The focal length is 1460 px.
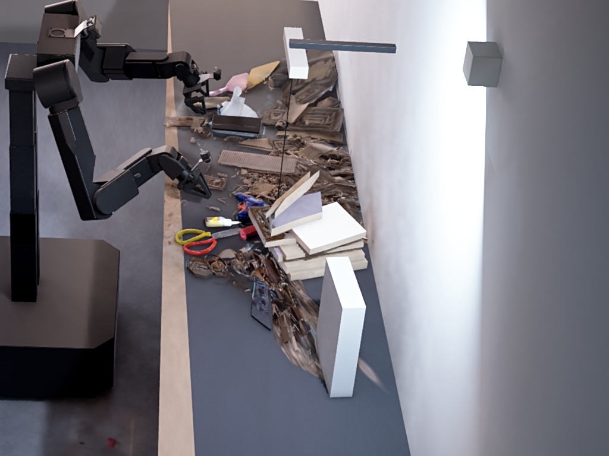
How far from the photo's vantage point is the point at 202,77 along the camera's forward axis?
4.802m

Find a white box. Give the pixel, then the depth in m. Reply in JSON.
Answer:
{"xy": [343, 351], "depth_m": 3.780}

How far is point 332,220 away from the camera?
14.186 ft

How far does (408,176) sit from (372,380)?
0.562 metres

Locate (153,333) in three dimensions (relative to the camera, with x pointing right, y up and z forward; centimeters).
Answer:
(-53.0, -37.3, 512.0)

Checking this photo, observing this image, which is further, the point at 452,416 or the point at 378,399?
the point at 378,399

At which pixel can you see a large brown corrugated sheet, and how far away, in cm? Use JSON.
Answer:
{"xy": [269, 165], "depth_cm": 475.1}

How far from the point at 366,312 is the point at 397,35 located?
31.30 inches

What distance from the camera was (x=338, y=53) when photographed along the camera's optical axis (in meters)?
5.248

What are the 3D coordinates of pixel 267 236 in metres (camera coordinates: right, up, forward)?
(-0.107, -0.025, 4.253)

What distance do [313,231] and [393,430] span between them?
74.4cm

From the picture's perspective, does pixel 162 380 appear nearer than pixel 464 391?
No

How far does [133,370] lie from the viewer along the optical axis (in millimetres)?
4947

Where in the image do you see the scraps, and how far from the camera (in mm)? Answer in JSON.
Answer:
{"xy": [292, 339], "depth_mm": 4039}

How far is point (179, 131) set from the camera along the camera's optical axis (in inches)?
193.50

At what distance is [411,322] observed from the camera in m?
3.762

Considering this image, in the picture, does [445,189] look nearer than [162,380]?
Yes

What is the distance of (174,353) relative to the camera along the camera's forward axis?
12.963ft

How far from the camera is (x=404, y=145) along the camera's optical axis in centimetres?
393.1

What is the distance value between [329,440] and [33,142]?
142.1 cm
